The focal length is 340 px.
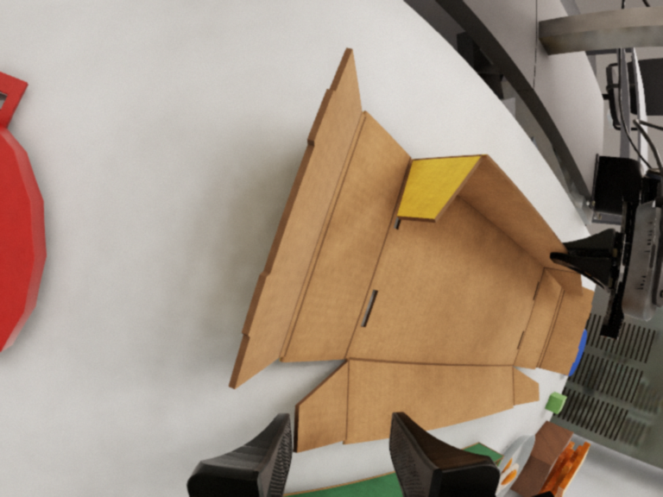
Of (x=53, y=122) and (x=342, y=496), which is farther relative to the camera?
(x=342, y=496)

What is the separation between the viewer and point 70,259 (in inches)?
4.54

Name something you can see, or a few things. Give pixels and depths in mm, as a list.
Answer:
- bread slice [584, 450]: 475 mm

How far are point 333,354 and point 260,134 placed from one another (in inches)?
5.14

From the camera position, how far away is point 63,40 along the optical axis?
0.094m

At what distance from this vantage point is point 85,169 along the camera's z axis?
11.4cm

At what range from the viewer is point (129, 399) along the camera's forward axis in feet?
0.448

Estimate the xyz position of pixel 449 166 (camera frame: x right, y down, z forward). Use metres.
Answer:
(0.067, -0.047, 0.179)

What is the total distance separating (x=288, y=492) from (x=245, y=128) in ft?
0.803

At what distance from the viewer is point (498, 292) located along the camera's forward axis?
0.311m

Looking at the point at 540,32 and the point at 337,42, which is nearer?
the point at 337,42

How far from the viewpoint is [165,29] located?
120 mm

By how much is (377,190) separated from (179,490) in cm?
22.1

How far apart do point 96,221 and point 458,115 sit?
0.252 meters

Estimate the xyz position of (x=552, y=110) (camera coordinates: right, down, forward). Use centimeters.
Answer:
(24.4, -15.2, 29.5)

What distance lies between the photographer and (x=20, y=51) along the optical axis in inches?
3.27

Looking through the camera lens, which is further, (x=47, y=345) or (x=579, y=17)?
(x=579, y=17)

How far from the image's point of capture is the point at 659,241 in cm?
16.1
